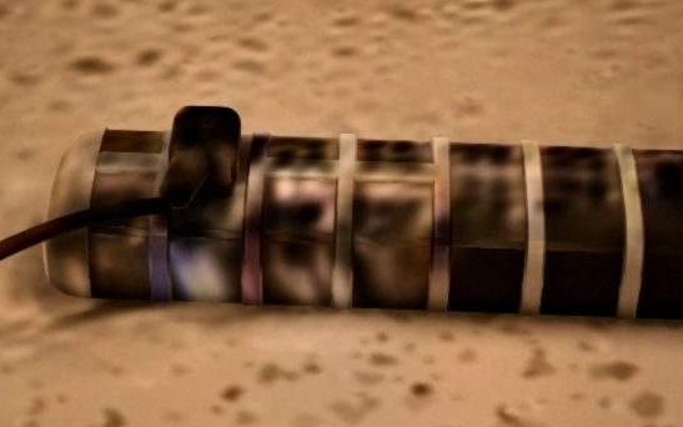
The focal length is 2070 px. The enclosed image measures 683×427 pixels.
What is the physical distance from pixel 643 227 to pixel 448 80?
0.538 ft

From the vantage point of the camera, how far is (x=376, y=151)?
2.442 ft

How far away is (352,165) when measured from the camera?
2.407 feet

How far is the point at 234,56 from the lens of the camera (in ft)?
2.84

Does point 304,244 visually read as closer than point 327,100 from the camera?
Yes

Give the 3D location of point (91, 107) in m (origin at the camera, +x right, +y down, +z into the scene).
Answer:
(-0.100, -0.042, 0.830)

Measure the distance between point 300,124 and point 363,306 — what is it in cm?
12.0

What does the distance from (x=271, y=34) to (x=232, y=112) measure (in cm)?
15.8

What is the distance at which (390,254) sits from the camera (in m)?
0.71

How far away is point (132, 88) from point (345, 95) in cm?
8.6

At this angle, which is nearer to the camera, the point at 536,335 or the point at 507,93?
the point at 536,335

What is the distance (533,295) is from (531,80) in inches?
6.28

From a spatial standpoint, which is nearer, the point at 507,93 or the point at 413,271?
the point at 413,271

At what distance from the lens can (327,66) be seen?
2.823ft

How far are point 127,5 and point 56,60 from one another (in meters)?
0.05

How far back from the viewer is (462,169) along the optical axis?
73.6cm

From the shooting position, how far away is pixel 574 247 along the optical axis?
28.03 inches

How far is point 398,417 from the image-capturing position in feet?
2.24

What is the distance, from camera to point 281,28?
0.89 meters

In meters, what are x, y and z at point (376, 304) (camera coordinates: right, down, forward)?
(0.012, 0.032, 0.728)

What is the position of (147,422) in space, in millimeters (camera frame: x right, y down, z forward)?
(-63, 68, 677)
